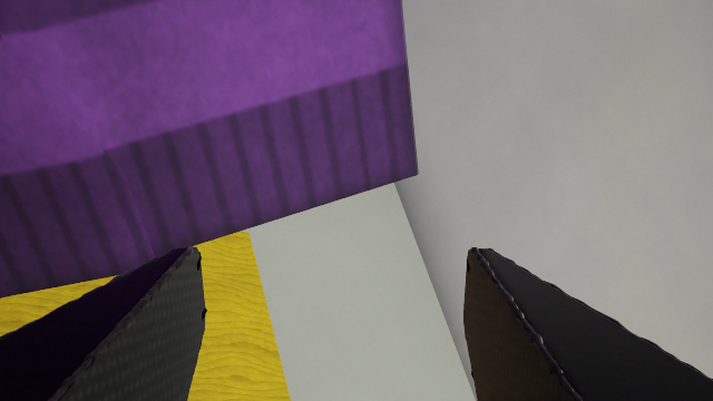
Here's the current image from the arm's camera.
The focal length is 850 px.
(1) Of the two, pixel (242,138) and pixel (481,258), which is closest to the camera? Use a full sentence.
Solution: Of pixel (242,138) and pixel (481,258), the camera is closer to pixel (481,258).
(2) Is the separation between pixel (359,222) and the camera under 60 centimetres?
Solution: No
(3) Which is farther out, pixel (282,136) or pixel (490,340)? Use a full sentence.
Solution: Seen from the camera, of pixel (282,136) and pixel (490,340) the further one is pixel (282,136).
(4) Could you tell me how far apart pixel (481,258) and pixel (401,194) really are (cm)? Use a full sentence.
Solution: The 3D distance between pixel (481,258) and pixel (401,194) comes to 77.9 centimetres.
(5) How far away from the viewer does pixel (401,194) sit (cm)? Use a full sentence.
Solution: The image puts pixel (401,194) at a depth of 88.2 centimetres.
